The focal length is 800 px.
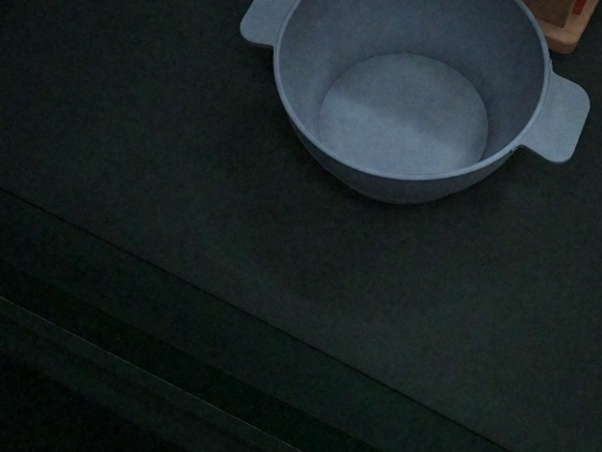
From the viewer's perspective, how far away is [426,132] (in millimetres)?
390

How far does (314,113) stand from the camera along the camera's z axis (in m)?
0.392

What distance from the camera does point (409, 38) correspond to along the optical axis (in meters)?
0.403

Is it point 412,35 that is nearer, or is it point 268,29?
point 268,29

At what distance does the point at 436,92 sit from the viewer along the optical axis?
0.399 m

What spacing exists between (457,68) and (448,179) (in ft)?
0.334

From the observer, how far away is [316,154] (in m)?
0.339

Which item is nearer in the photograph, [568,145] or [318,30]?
[568,145]

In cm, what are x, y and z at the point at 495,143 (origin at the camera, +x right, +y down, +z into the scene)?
(9.1, -3.9, 37.4)

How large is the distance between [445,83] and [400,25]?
0.120ft

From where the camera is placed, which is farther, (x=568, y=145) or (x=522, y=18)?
(x=522, y=18)

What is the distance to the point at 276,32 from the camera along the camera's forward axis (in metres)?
0.352

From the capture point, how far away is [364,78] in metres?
0.405

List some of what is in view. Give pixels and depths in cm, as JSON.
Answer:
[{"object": "light blue pot", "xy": [443, 99], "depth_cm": 39.7}]

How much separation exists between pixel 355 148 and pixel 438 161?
4.0 centimetres

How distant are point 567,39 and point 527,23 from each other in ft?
0.186

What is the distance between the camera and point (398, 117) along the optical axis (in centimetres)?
39.5

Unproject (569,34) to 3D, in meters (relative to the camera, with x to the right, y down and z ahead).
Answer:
(0.135, -0.096, 0.400)
